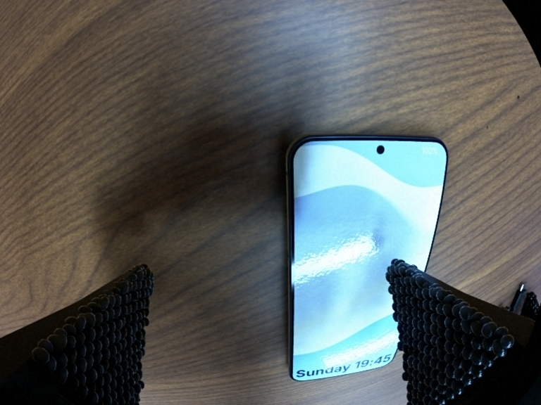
how far r the fingers from the phone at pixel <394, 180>
Give it in mm. Format: JSON
Answer:
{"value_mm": 65}
Forward distance along the tool axis, fingertips to the black charging cable plug (mm)? Format: JSON
Answer:
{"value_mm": 14}
Tell me the gap between the fingertips and pixel <63, 70>. Give it in mm. Format: JSON
Answer:
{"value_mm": 134}
Tell me the up/down offset of the black charging cable plug relative to the end effector's line of sight in the wrist image. Give it in mm. Format: JSON Use signs: + is down.
Answer:
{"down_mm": 71}
Across and up/down, how far is pixel <166, 28> from where the TCP is pointing (mm)? Format: JSON Use signs: + is right and down.
Answer:
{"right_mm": -41, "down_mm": -95}
